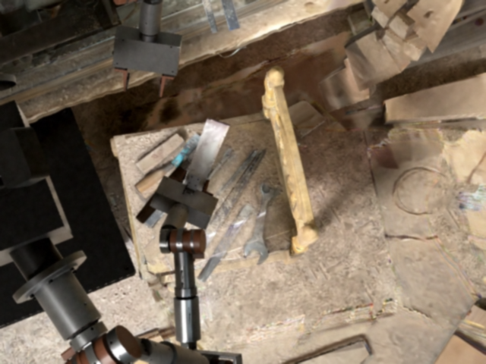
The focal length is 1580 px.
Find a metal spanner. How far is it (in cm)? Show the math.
Position in the image: (263, 252)
Endpoints: (255, 248), (261, 183)
Size in the image = √((261 − 255)² + (248 − 183)²) = 65 px
Actual size ≈ 16.6 cm
Depth = focal length × actual size / size in the image = 1580 × 16.6 / 65 = 403.5 cm
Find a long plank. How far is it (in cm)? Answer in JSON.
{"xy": [472, 103], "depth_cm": 436.4}
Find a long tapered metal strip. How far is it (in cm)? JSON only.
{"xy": [213, 228], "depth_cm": 398.3}
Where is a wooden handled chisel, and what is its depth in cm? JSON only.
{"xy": [141, 186], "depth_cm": 396.0}
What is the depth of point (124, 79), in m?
3.518
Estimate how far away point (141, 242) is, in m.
3.970
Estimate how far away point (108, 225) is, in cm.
399.4
